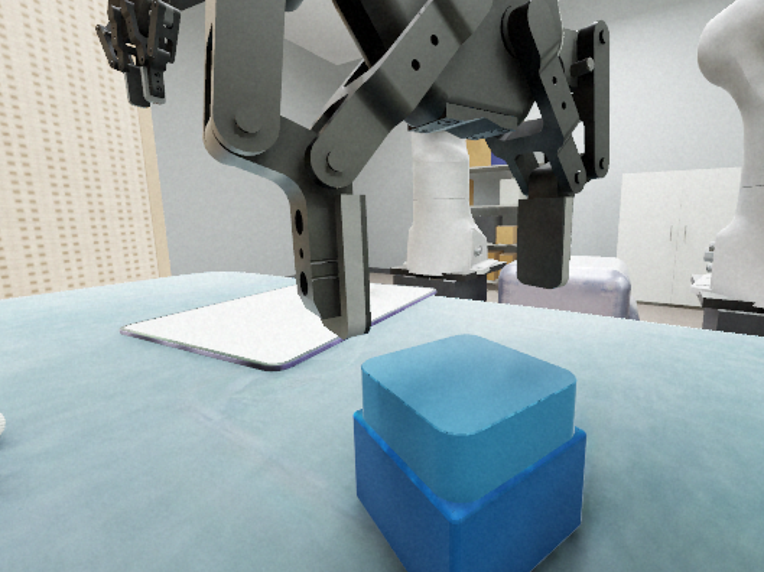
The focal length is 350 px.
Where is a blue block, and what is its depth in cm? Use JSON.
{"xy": [464, 487], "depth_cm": 9.2}
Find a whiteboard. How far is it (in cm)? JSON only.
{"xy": [288, 328], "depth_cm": 34.8}
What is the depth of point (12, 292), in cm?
71.9
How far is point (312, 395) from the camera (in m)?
0.228
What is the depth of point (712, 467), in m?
0.159
